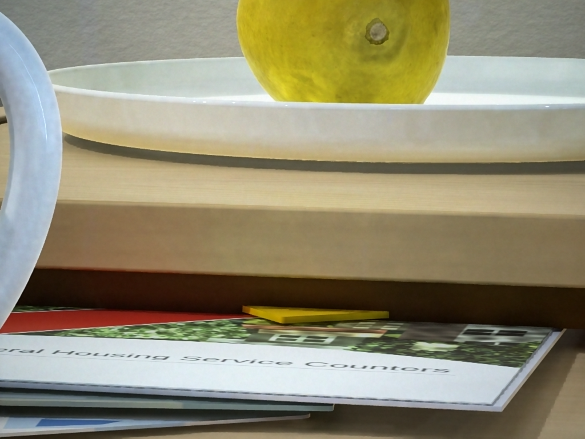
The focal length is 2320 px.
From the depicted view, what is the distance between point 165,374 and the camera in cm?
51.0

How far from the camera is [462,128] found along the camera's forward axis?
0.670 meters

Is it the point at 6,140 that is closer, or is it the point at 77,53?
the point at 6,140

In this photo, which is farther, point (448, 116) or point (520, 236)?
point (448, 116)

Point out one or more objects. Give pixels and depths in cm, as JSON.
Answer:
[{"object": "thin yellow slab", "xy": [290, 315], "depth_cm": 59.1}]

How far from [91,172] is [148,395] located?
18.8cm

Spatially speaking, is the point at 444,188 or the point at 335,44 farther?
the point at 335,44

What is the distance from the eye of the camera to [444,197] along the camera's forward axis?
2.023 feet

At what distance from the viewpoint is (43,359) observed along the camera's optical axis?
20.84 inches

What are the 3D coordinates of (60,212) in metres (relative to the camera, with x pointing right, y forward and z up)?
(-0.061, 0.608, 0.002)

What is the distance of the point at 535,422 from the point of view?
504 millimetres

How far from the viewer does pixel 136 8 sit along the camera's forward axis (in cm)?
121.2

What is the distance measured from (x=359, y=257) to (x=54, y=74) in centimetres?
25.4

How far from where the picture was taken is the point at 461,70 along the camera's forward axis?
92.2 cm

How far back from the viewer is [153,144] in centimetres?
70.9

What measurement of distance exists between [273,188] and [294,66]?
10.0cm

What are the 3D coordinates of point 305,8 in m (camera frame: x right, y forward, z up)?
(0.004, 0.721, 0.066)

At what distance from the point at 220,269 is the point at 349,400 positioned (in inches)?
4.81
